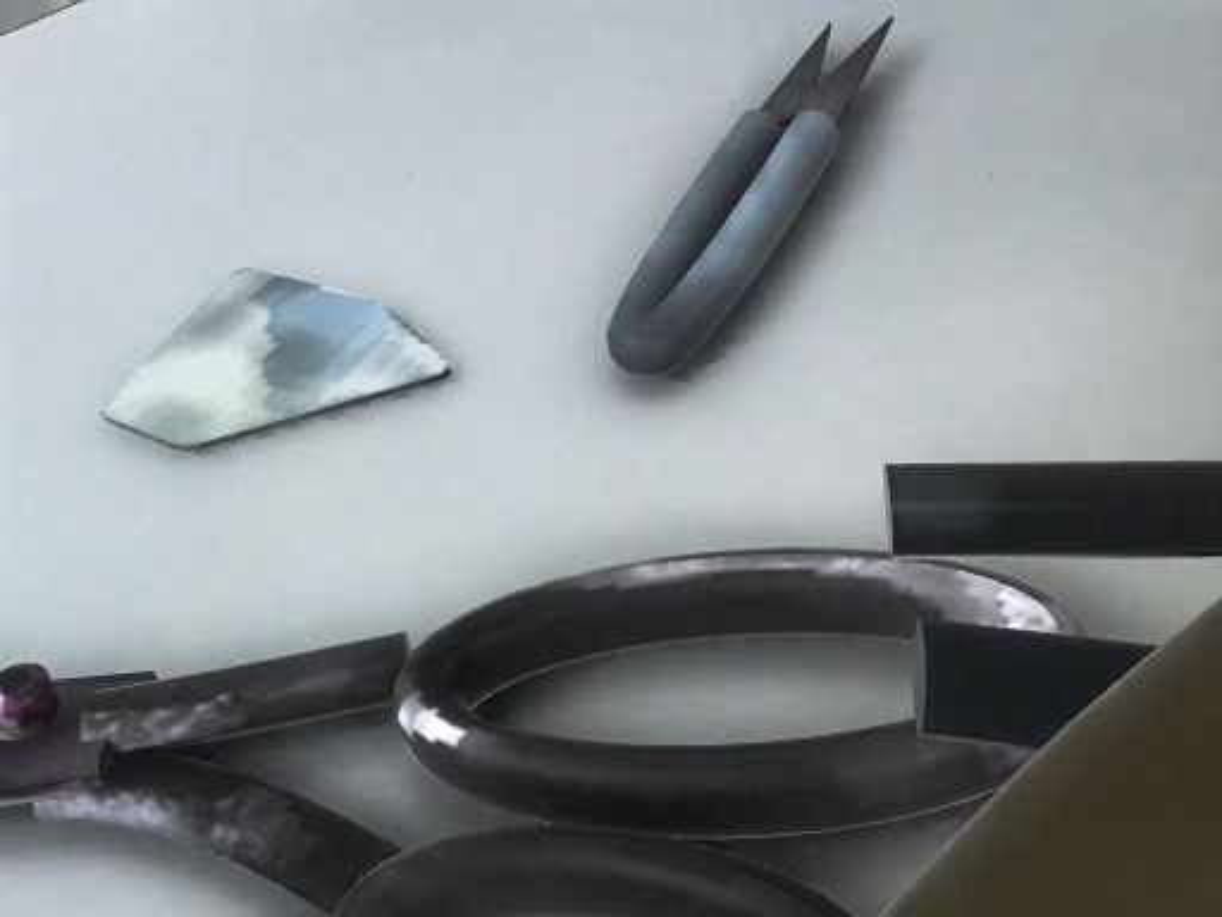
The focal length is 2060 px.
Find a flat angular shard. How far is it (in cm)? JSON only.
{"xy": [266, 323], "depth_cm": 36.0}
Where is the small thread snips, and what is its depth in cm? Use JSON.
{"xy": [755, 189], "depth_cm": 34.6}
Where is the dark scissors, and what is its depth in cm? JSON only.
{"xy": [767, 786], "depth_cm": 23.6}
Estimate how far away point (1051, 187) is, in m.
0.35
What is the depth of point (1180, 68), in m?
0.37
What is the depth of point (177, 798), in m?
0.26
